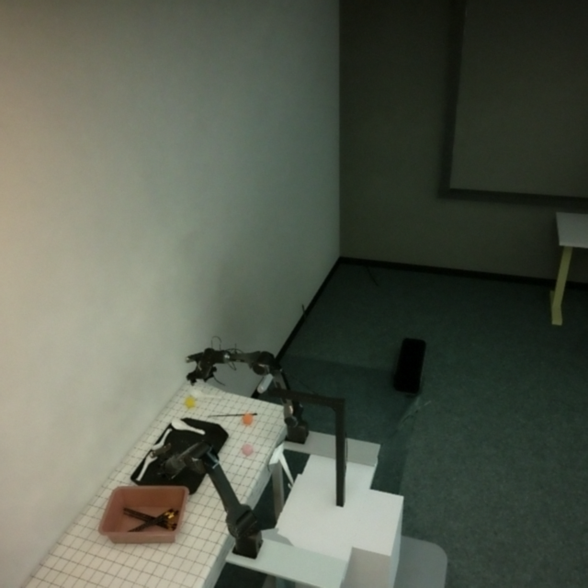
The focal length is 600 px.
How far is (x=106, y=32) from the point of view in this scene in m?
2.134

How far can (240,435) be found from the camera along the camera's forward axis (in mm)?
2714

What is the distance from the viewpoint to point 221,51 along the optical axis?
117.34 inches

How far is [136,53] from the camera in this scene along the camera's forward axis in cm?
231.9

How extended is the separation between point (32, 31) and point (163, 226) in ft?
3.310

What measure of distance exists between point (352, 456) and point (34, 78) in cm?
185.4

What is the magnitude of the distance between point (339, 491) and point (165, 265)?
1.246 m

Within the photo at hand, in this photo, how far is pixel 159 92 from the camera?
250.3 cm

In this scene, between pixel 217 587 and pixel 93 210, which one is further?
pixel 217 587

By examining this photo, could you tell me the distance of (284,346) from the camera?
14.802 feet

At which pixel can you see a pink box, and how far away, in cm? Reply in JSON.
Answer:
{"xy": [140, 495], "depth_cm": 235.8}

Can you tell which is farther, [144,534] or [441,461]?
[441,461]

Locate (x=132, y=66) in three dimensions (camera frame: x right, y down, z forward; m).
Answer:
(-0.620, -0.875, 2.307)

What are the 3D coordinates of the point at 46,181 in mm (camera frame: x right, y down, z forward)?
(-805, -366, 1951)

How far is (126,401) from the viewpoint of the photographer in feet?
8.438

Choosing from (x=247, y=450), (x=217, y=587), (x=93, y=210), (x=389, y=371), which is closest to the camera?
(x=93, y=210)

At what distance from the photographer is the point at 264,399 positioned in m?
4.084

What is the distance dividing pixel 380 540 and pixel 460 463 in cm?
145.6
